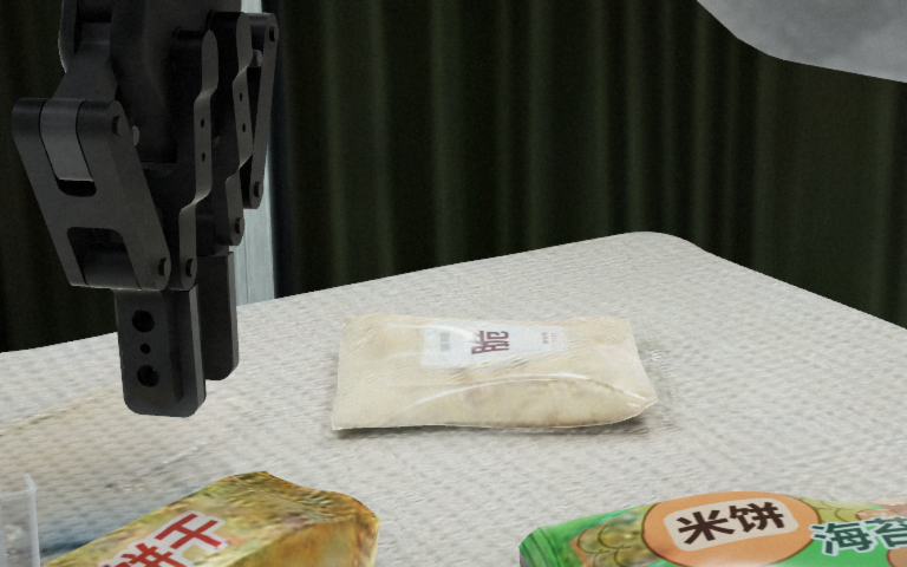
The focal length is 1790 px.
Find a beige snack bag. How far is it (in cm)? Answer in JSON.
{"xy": [423, 352], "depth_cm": 82.8}
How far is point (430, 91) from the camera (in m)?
1.25
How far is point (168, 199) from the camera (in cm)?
46.8
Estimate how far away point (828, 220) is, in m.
1.35
